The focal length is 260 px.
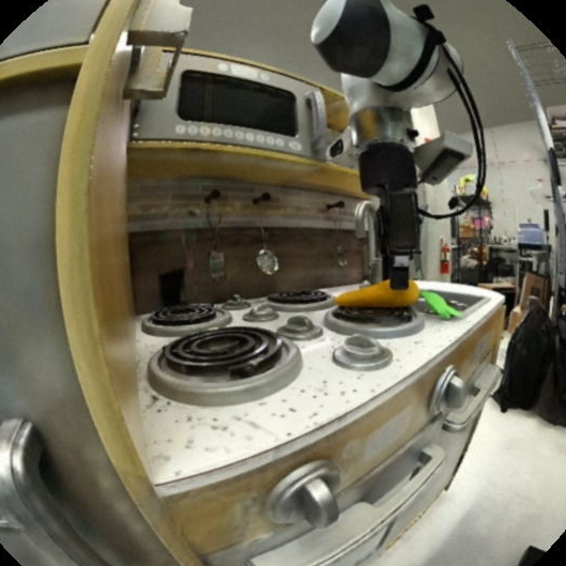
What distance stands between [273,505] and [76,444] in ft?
0.350

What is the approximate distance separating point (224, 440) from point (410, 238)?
234mm

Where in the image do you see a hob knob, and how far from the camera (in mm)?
(354, 348), 205 mm

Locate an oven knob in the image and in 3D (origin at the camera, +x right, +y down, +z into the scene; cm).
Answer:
[319, 511], at (2.1, 12.4, 9.9)

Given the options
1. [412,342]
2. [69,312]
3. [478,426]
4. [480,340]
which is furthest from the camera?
[478,426]

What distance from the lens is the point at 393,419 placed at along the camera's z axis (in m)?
0.177

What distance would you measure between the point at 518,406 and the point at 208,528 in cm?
125.4

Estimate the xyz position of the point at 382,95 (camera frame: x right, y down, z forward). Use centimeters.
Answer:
(12.1, -22.9, 23.9)

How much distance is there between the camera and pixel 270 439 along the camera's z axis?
0.375ft

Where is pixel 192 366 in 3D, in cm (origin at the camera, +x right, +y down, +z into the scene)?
(-6.4, 5.9, 16.7)

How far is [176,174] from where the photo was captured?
1.231ft

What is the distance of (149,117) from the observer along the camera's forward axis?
25.0cm

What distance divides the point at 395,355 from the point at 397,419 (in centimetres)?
5.8

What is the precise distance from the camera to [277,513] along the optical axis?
0.104m

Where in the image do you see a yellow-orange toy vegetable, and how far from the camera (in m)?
(379, 290), 0.305 m

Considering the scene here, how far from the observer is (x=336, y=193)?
59.4 centimetres

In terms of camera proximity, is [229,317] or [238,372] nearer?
[238,372]

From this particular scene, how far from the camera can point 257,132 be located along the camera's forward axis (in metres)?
0.331

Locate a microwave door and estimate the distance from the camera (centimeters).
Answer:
(230, 119), 31.6 centimeters

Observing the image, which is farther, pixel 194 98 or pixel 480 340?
pixel 480 340

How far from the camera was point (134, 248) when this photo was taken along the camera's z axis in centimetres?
39.2
